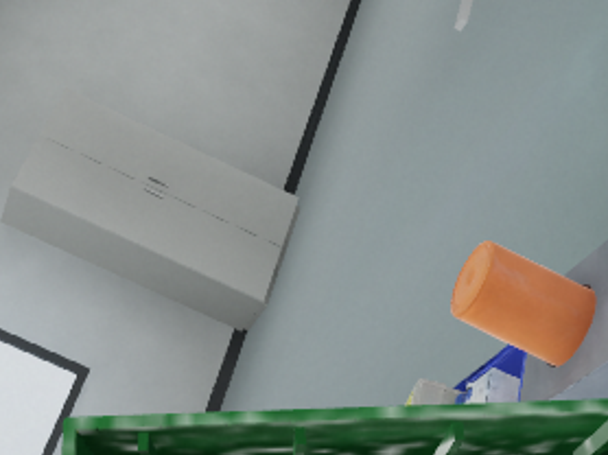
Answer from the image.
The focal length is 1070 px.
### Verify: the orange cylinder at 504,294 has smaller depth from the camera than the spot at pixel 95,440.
no

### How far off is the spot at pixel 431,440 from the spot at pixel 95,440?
4 cm

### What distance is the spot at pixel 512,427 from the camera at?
11 cm

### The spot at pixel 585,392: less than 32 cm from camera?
no

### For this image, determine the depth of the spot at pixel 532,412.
11 cm

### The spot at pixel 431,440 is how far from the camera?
12 cm

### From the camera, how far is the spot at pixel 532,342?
59 cm

